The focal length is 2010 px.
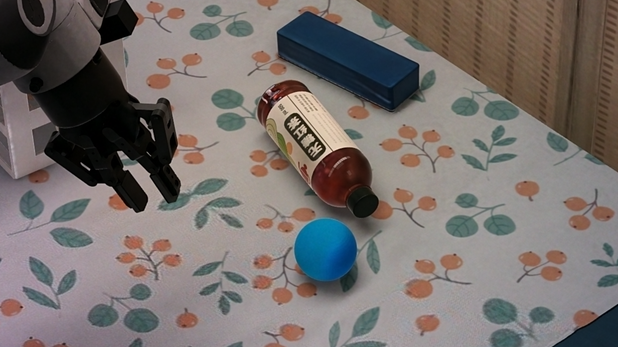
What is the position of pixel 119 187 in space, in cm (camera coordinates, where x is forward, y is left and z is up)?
(186.7, 17.6, -1.3)

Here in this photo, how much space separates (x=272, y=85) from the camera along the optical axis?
217.1cm

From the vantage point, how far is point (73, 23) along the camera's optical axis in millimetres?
1751

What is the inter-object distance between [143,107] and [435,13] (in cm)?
94.3

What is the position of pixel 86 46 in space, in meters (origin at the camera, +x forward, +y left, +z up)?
(1.761, 0.195, 0.112)

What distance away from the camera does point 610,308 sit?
1.99 meters

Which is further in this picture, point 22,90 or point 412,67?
point 412,67

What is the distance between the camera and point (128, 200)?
1875 millimetres

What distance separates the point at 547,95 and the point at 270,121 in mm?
512

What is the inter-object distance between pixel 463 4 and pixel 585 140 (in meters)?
0.25

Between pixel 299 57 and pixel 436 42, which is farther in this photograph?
pixel 436 42

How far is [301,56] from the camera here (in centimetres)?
227.4

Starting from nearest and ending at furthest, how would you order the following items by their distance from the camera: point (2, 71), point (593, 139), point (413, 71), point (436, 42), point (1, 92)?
point (2, 71) < point (1, 92) < point (413, 71) < point (593, 139) < point (436, 42)

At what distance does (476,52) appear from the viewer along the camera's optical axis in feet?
8.64

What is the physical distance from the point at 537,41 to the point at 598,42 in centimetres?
11.8

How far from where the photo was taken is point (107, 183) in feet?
6.12

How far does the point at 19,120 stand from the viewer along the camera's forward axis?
2108 millimetres

